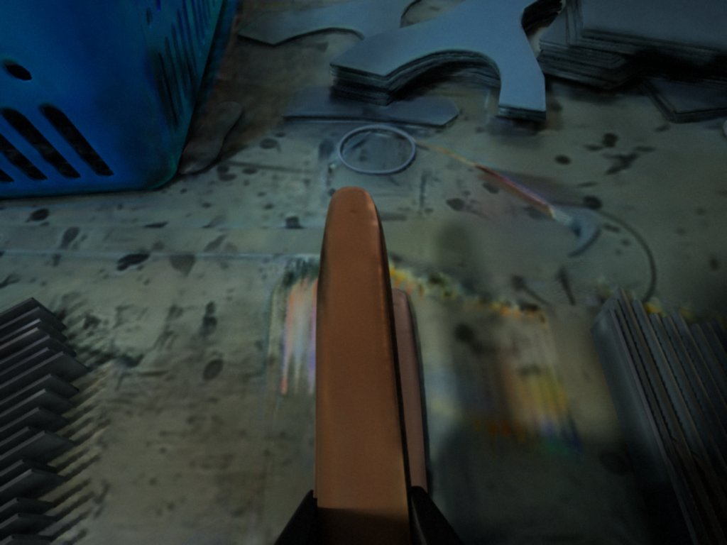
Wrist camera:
Q: How does the arm need to move the fingertips, in the gripper frame, to reach the blue plastic basket near (106, 74) (inches)? Reply in plain English.
A: That's 4.4in to the left, 4.6in up and 4.7in forward.
Q: How far into the scene is the thin grey ring near (390, 130), counting from the camera (inches)? Reply in plain English.
A: Estimated at 10.6in.
Q: Calculate the tool-frame translation, excluding approach, that aligns the gripper with the thin grey ring near (390, 130). (in inches) Reply in plain English.
A: Shift it 0.8in to the right and 3.9in up.
